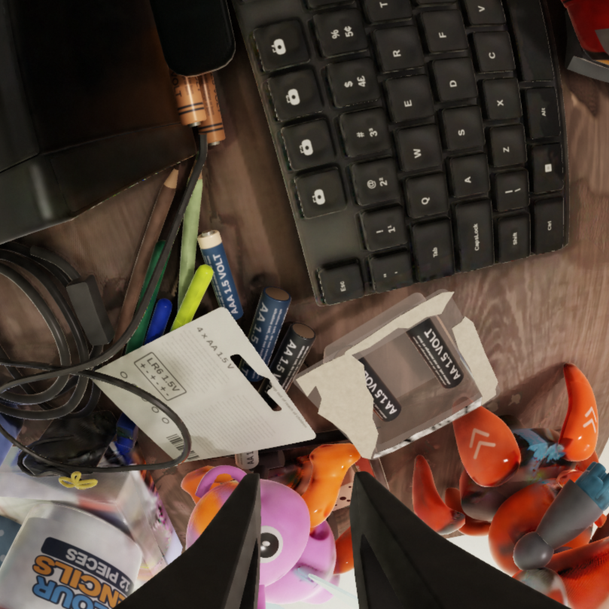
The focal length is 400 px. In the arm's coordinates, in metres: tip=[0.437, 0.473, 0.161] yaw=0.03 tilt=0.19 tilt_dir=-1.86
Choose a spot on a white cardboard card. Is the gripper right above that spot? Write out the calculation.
White cardboard card: at (216, 423)
Where the gripper would land: (308, 284)
Offset right in the picture ≈ -0.047 m
Offset up in the picture ≈ -0.076 m
Picture right, in the arm's axes = (cos(yaw), sin(yaw)) = (cos(0.03), sin(0.03)) = (1.000, 0.030)
Picture up, in the arm's axes = (-sin(yaw), cos(yaw)) = (-0.030, 1.000)
Move = offset right × picture right + offset up × picture up = -0.047 × (1.000, 0.030) + (-0.076) × (-0.030, 1.000) = (-0.045, -0.077) m
Target = tip + move = (0.437, 0.473) + (-0.045, -0.077) = (0.392, 0.396) m
Length of the move = √((-0.045)² + (-0.077)²) = 0.089 m
Lined up (within 0.02 m)? 0.089 ≥ 0.02, so no
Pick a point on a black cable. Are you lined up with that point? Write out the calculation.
Black cable: at (59, 370)
Where the gripper would land: (308, 284)
Offset right in the picture ≈ -0.097 m
Offset up in the picture ≈ -0.010 m
Picture right, in the arm's axes = (cos(yaw), sin(yaw)) = (cos(0.03), sin(0.03)) = (1.000, 0.030)
Picture up, in the arm's axes = (-sin(yaw), cos(yaw)) = (-0.030, 1.000)
Move = offset right × picture right + offset up × picture up = -0.097 × (1.000, 0.030) + (-0.010) × (-0.030, 1.000) = (-0.097, -0.013) m
Target = tip + move = (0.437, 0.473) + (-0.097, -0.013) = (0.340, 0.460) m
Length of the move = √((-0.097)² + (-0.013)²) = 0.098 m
Lined up (within 0.02 m)? 0.098 ≥ 0.02, so no
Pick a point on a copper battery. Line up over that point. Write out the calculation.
Copper battery: at (190, 100)
Where the gripper would land: (308, 284)
Offset right in the picture ≈ -0.046 m
Offset up in the picture ≈ 0.083 m
Picture right, in the arm's axes = (cos(yaw), sin(yaw)) = (cos(0.03), sin(0.03)) = (1.000, 0.030)
Picture up, in the arm's axes = (-sin(yaw), cos(yaw)) = (-0.030, 1.000)
Move = offset right × picture right + offset up × picture up = -0.046 × (1.000, 0.030) + 0.083 × (-0.030, 1.000) = (-0.048, 0.082) m
Target = tip + move = (0.437, 0.473) + (-0.048, 0.082) = (0.389, 0.555) m
Length of the move = √((-0.048)² + 0.082²) = 0.095 m
Already lined up (within 0.02 m)? 0.095 ≥ 0.02, so no
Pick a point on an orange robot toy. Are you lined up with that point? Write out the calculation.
Orange robot toy: at (537, 538)
Where the gripper would land: (308, 284)
Offset right in the picture ≈ 0.099 m
Offset up in the picture ≈ -0.061 m
Picture right, in the arm's axes = (cos(yaw), sin(yaw)) = (cos(0.03), sin(0.03)) = (1.000, 0.030)
Picture up, in the arm's axes = (-sin(yaw), cos(yaw)) = (-0.030, 1.000)
Move = offset right × picture right + offset up × picture up = 0.099 × (1.000, 0.030) + (-0.061) × (-0.030, 1.000) = (0.101, -0.058) m
Target = tip + move = (0.437, 0.473) + (0.101, -0.058) = (0.538, 0.415) m
Length of the move = √(0.101² + (-0.058)²) = 0.116 m
Lined up (within 0.02 m)? 0.116 ≥ 0.02, so no
